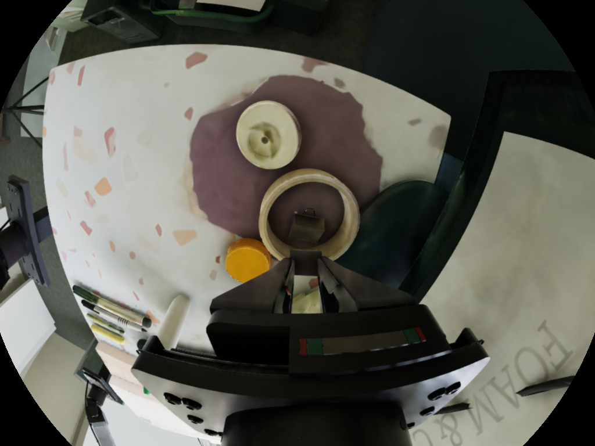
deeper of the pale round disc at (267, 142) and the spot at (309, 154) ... the spot at (309, 154)
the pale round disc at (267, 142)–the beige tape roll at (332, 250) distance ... 4.4in
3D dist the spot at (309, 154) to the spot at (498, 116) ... 6.8in
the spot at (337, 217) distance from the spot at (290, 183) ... 2.7in
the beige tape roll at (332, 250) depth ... 8.0in
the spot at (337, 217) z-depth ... 8.3in
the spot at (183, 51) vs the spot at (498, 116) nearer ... the spot at (498, 116)
